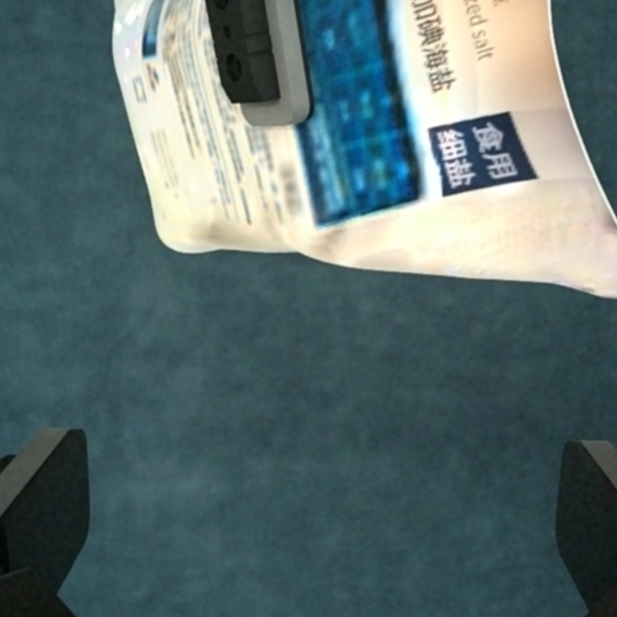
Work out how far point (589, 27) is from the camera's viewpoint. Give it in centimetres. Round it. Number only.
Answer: 36
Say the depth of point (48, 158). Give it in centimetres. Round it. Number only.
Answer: 37
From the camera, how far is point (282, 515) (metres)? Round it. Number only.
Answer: 0.38
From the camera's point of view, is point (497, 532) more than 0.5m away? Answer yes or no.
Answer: no
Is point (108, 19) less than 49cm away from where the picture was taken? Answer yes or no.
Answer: yes
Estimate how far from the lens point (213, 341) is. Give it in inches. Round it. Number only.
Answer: 15
